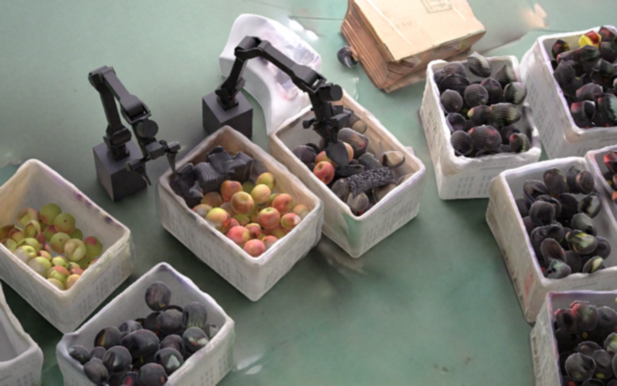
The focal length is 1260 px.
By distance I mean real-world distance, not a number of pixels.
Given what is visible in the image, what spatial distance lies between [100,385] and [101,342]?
0.181 meters

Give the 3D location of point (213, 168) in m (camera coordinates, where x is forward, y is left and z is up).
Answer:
(4.459, 0.337, 0.087)

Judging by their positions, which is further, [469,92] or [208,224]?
[469,92]

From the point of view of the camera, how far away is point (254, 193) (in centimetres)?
442.4

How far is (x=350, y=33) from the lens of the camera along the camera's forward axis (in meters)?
5.177

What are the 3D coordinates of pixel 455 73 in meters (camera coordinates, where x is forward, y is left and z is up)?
(4.726, -0.549, 0.447)

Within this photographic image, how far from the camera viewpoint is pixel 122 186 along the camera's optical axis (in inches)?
183.25

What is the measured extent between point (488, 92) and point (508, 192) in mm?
439

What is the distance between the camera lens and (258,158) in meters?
4.517

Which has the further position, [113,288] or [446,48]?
[446,48]

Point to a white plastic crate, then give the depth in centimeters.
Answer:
(241, 264), 430.2 centimeters

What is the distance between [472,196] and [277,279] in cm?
83.3

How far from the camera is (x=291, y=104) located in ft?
15.886

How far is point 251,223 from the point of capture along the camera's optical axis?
14.464ft

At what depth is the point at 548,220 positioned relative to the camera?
440.5 cm

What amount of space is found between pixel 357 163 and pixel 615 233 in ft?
3.105

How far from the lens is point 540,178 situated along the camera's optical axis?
15.185 ft

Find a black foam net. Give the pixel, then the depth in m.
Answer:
[343,158], 4.433 m

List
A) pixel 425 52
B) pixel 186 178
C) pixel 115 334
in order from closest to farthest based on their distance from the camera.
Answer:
pixel 115 334, pixel 186 178, pixel 425 52
